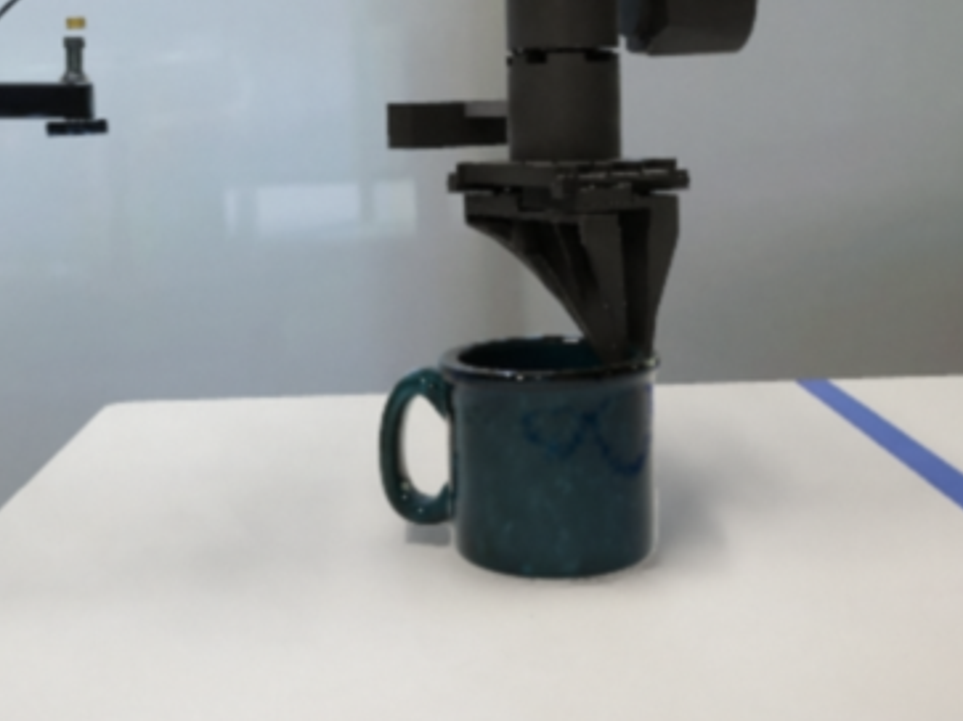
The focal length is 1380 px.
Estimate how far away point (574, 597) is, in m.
0.59
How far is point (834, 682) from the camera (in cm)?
49.4
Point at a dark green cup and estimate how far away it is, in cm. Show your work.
Location: (577, 438)
Opposite edges: (379, 455), (654, 459)
Size in pixels = sqrt((654 - 379)**2 + (459 - 455)**2) = 275 px
Actual size ~ 13.1 cm
Depth = focal length * actual size / size in pixels = 1380 * 13.1 / 275 = 65.7 cm
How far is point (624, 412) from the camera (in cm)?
60.8
